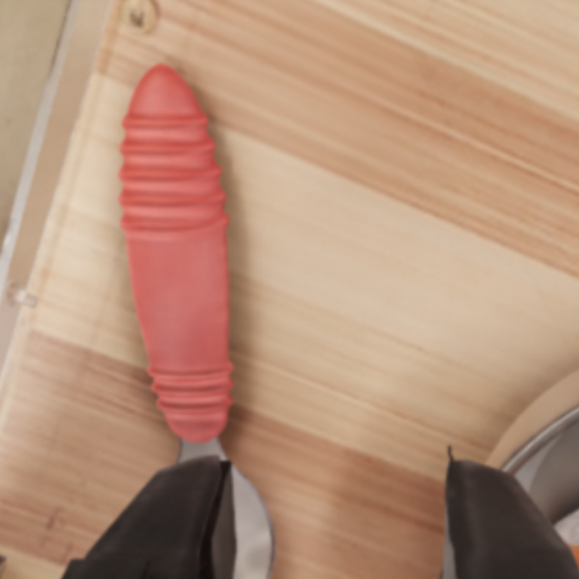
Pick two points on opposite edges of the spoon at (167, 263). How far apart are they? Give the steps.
True size ≈ 2.1 cm
Opposite edges: (129, 266), (227, 259)
Size in pixels = √((227 - 129)² + (266 - 259)²) = 98 px
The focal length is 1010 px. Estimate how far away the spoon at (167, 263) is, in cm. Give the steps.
Distance from the camera = focal length · true size / size in pixels = 1010 · 2.1 / 98 = 21.6 cm
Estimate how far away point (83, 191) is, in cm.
21.9
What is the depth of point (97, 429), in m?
0.24
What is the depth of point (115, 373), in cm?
23.7
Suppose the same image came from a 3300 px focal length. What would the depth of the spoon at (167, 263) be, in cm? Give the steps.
Distance from the camera = focal length · true size / size in pixels = 3300 · 2.1 / 98 = 70.7 cm
